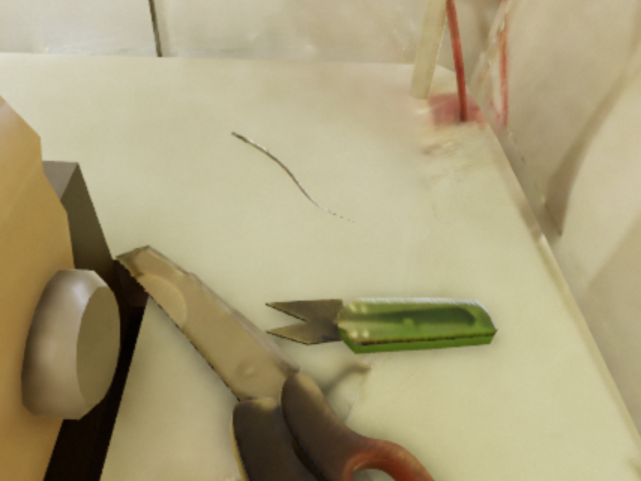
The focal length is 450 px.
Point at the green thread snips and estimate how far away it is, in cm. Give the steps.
Pixel: (376, 334)
Edge pixels: (269, 329), (493, 321)
Apparent size = sqrt((493 - 269)^2 + (329 - 321)^2) = 224 px
Physical size: about 10.7 cm
Distance from the camera = focal length * physical size / apparent size = 450 * 10.7 / 224 = 21.5 cm
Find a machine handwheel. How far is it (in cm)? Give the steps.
Pixel: (65, 332)
Edge pixels: (61, 419), (83, 270)
Apparent size = sqrt((83 - 61)^2 + (419 - 270)^2) = 151 px
Physical size: about 5.4 cm
Distance from the camera = focal length * physical size / apparent size = 450 * 5.4 / 151 = 16.1 cm
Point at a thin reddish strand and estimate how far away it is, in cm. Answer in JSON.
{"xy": [458, 63], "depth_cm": 30.5}
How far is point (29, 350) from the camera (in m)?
0.15
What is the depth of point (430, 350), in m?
0.21
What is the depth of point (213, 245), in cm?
25.4
